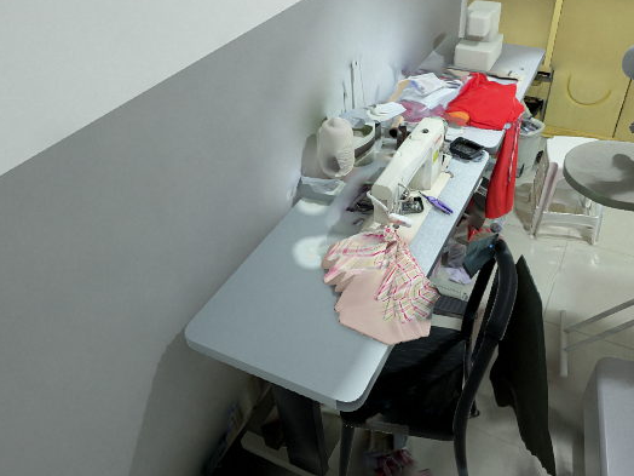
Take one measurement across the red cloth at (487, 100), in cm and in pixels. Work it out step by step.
True size ≈ 28.4 cm
Edge pixels: (457, 94), (523, 107)
Size in the image = √((523 − 457)² + (107 − 94)²) = 67 px
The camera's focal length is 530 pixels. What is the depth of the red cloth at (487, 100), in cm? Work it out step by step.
Depth = focal length × true size / size in the image = 530 × 28.4 / 67 = 224.7 cm
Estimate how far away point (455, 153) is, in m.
2.001
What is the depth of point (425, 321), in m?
1.397
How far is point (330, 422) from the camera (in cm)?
196.4
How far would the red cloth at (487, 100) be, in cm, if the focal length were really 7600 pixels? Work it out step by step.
Depth = focal length × true size / size in the image = 7600 × 28.4 / 67 = 3221.5 cm
